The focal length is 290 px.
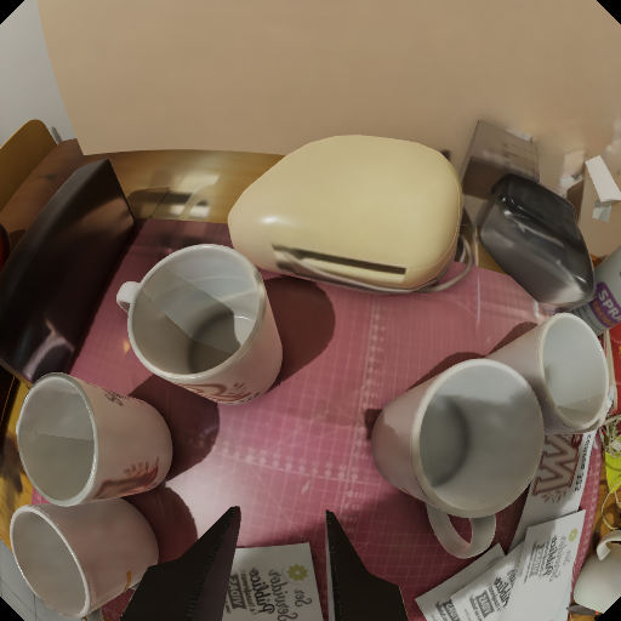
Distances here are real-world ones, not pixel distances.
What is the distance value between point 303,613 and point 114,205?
0.43m

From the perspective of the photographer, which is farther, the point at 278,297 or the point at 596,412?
the point at 278,297

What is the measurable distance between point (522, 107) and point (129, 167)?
21.43 inches

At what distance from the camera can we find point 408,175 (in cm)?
21.5

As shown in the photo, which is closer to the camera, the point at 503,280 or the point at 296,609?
the point at 296,609

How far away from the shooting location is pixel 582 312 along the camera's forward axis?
0.655 feet

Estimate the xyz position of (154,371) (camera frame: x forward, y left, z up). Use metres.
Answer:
(0.131, 0.079, -0.031)

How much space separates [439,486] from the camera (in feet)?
0.57

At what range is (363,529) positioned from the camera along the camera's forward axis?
176mm

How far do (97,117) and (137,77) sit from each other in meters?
0.13

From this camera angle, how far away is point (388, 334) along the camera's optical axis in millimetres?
244

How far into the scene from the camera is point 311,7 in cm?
18.2

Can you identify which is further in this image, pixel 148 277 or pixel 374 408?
pixel 374 408

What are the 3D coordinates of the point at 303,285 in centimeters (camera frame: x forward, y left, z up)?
(26.4, 0.6, 2.3)

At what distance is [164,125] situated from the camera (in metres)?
0.34

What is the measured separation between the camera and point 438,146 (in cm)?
28.6

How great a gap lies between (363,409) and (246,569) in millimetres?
163

